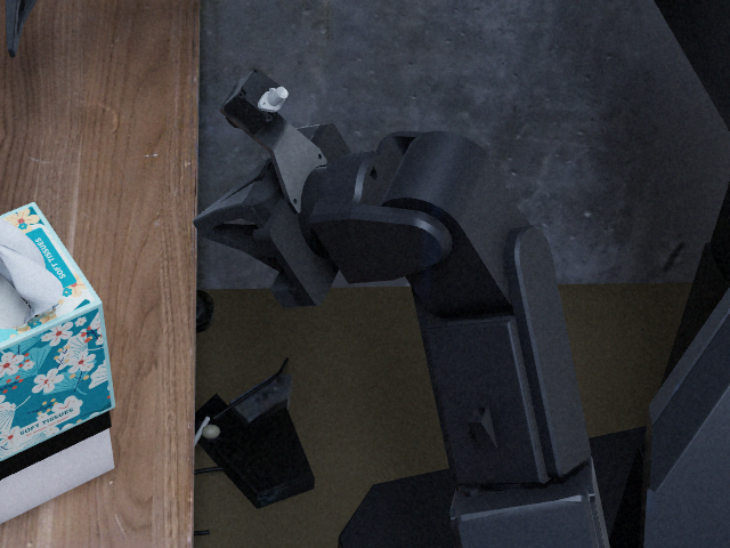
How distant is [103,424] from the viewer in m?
1.242

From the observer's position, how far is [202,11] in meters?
2.102

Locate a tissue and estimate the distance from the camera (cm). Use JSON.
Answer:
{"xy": [22, 262], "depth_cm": 108.0}

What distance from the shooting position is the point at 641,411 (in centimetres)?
241.8

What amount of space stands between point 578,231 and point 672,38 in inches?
15.59

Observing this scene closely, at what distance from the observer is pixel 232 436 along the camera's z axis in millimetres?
2311

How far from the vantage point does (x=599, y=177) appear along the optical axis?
7.821ft

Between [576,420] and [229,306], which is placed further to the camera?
[229,306]

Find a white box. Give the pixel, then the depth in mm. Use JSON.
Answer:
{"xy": [70, 464], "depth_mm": 1258}

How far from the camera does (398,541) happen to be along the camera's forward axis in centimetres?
197.8

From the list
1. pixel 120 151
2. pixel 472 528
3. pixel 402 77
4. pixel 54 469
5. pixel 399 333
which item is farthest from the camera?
pixel 399 333

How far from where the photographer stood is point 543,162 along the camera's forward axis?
2.353 m

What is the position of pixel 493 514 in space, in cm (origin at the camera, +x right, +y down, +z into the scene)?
(7.4, 13.9, 93.6)

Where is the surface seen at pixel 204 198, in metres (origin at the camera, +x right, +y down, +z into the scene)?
(-0.235, -0.111, 2.372)

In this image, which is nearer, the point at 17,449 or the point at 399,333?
the point at 17,449

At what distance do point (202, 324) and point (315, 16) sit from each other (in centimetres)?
56.3

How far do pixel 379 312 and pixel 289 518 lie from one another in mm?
396

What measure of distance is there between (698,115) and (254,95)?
4.840 feet

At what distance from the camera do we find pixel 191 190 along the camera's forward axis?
1.494 m
